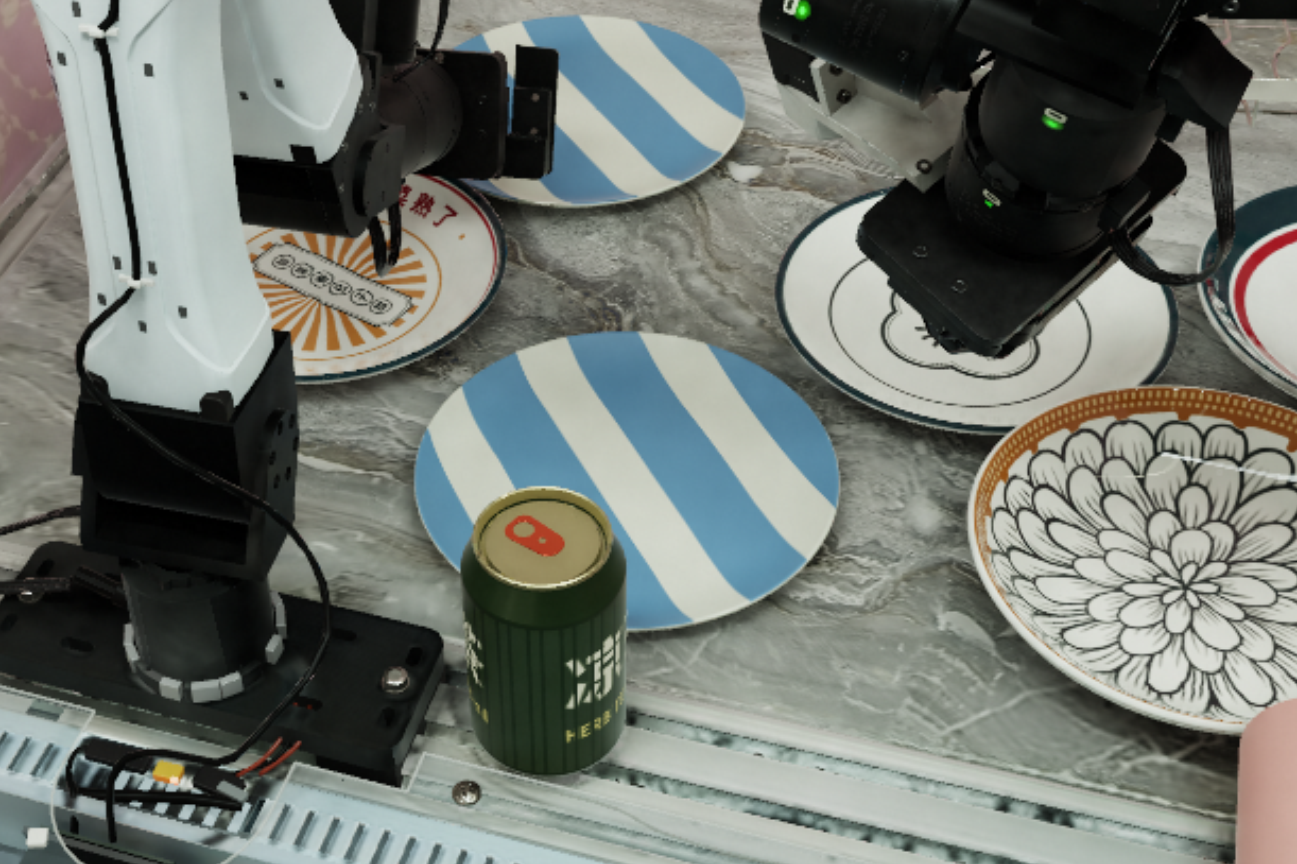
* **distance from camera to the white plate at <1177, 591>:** 857 millimetres
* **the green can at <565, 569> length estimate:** 123 millimetres
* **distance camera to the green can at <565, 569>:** 749 millimetres
